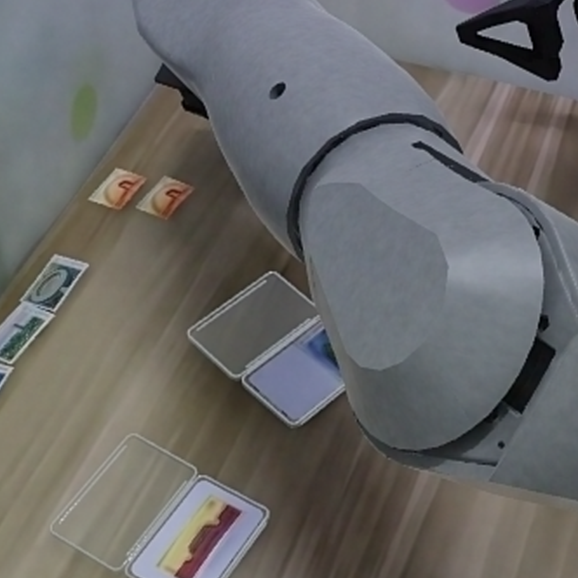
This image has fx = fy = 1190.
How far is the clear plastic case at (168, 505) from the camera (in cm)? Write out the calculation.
True size ≈ 8.4 cm
Edge pixels: (127, 577), (192, 465)
Size in the image = sqrt((192 - 127)^2 + (577 - 465)^2) = 129 px
Distance = focal length * true size / size in the image = 1190 * 8.4 / 129 = 77.5 cm
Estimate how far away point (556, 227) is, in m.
0.448
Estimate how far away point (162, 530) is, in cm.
75.8
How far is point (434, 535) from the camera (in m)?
0.763
